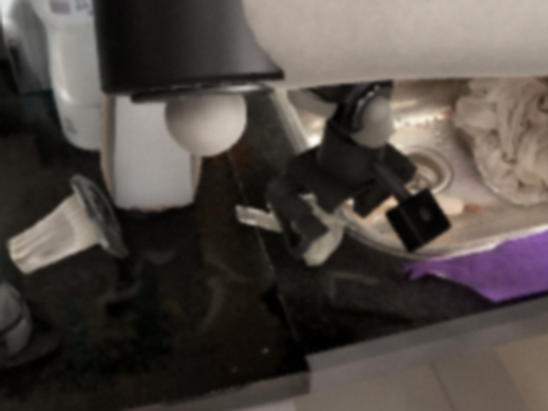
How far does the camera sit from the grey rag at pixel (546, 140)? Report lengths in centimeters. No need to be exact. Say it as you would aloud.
One hundred fourteen centimetres

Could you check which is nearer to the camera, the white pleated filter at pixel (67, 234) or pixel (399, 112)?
The white pleated filter at pixel (67, 234)

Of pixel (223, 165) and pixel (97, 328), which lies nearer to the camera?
Pixel (97, 328)

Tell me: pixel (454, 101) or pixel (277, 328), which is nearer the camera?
Pixel (277, 328)

